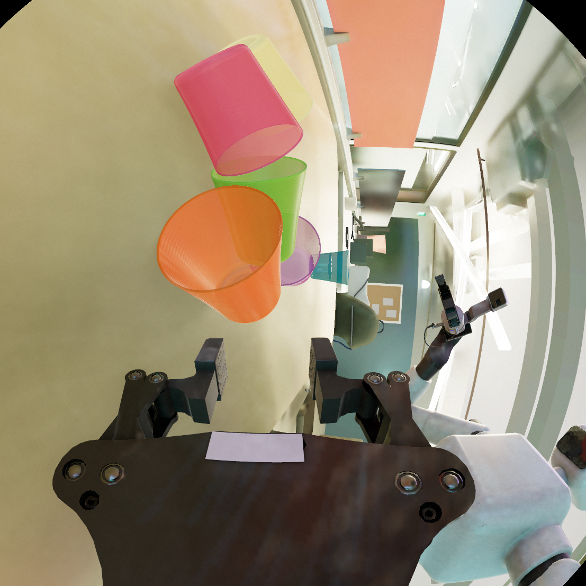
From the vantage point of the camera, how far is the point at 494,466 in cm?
28.7

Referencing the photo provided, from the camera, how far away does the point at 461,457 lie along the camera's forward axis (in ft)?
1.10

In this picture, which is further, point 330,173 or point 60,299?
point 330,173

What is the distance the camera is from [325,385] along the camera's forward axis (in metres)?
0.08

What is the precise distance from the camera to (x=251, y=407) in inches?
11.71

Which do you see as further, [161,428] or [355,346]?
[355,346]

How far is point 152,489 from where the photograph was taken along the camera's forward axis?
0.121 feet

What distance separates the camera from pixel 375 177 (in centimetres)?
161.8

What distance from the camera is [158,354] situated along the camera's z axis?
0.493 feet

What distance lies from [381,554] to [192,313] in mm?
183

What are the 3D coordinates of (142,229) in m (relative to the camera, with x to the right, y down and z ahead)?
(-0.083, -0.037, 0.134)

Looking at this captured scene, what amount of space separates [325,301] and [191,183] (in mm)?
697

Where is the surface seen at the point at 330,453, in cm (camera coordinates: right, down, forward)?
(0.8, 3.3, 5.0)

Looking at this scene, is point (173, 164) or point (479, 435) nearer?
point (173, 164)

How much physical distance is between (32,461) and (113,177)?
0.455 feet

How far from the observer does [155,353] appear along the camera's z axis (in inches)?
5.82

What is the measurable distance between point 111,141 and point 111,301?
83 millimetres
